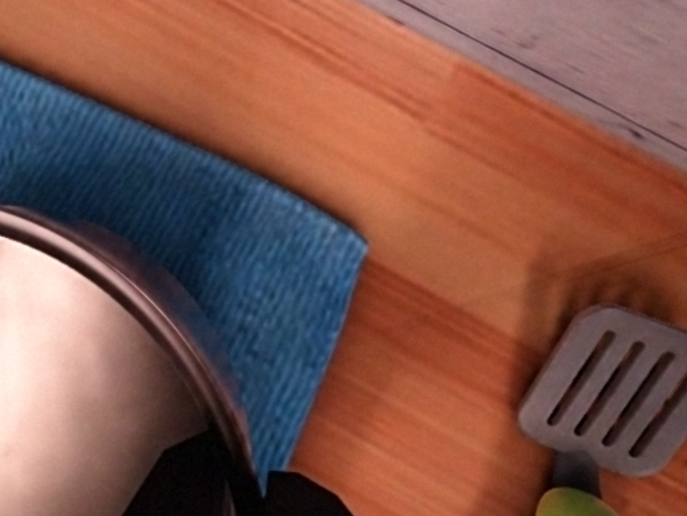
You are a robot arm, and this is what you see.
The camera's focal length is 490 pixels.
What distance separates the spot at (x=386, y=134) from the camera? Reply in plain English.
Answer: Depth: 11.3cm.
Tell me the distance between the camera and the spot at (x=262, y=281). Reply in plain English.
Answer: Its depth is about 11.0cm.
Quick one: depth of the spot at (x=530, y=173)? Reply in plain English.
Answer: I'd estimate 12.1cm.
